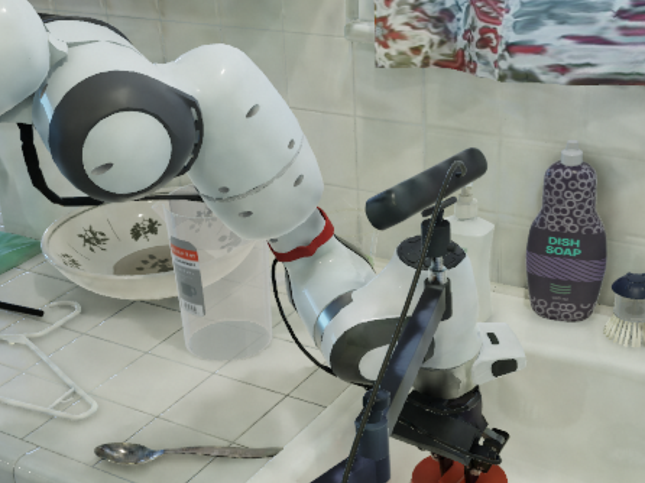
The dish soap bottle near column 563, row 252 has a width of 0.3 ft.
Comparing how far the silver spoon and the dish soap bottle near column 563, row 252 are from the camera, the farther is the dish soap bottle.
